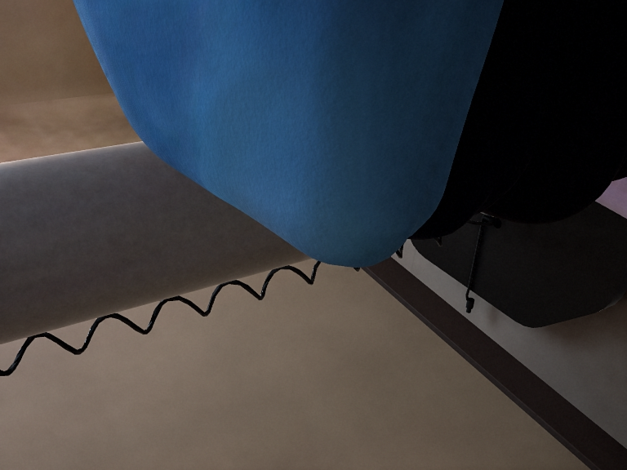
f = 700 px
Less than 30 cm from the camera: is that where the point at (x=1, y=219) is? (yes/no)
no
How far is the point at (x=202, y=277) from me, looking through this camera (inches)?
about 29.9 in
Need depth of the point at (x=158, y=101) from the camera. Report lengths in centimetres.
about 20.1 cm
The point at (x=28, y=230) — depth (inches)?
about 25.2 in
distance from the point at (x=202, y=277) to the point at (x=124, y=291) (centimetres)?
about 8.9 cm
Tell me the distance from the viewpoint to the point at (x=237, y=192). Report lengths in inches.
about 7.4 in
